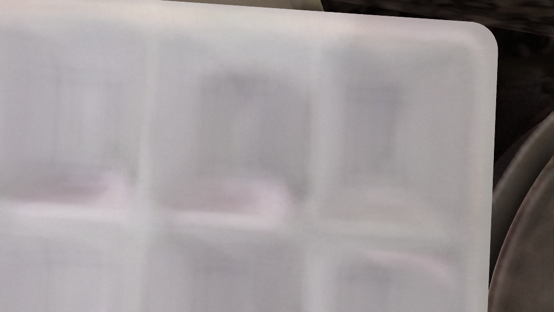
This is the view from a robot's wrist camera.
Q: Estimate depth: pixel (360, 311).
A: 140 mm
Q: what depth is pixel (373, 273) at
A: 139 mm
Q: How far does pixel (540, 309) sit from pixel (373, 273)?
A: 63 mm
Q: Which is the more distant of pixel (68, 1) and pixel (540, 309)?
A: pixel (540, 309)
